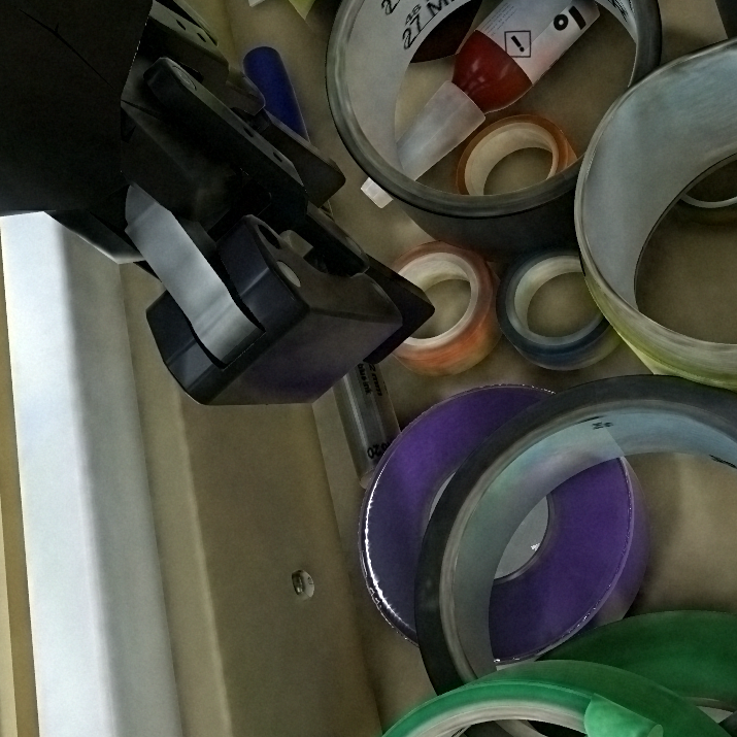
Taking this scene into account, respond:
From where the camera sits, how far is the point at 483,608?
0.30 meters

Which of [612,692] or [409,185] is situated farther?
[409,185]

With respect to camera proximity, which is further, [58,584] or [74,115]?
[58,584]

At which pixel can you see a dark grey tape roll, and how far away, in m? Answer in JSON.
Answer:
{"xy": [515, 467], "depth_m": 0.297}

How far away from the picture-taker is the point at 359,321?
0.24m

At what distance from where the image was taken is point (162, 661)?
0.27 m

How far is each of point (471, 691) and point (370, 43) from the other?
0.19 meters

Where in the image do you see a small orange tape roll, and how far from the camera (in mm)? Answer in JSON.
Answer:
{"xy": [426, 264], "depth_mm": 368}

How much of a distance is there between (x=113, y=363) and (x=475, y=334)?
10.2 centimetres

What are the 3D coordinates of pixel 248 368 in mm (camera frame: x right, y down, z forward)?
(-21, 0, 221)

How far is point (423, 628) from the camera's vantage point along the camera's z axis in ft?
0.94

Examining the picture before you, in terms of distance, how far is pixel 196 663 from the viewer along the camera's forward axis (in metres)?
0.27

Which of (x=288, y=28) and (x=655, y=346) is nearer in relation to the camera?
(x=655, y=346)

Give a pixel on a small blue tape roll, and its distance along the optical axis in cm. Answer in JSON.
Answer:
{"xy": [574, 358], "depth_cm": 34.0}

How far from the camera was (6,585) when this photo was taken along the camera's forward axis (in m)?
0.47

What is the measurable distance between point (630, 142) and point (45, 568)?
16.6cm

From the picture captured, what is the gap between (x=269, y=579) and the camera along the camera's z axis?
306 mm

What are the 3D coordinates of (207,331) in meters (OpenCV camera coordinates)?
(-0.028, -0.006, 0.218)

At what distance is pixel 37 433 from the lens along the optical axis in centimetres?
28.4

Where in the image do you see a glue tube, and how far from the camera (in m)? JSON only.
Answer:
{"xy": [563, 13], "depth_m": 0.374}

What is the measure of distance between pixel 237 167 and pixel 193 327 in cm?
5.2
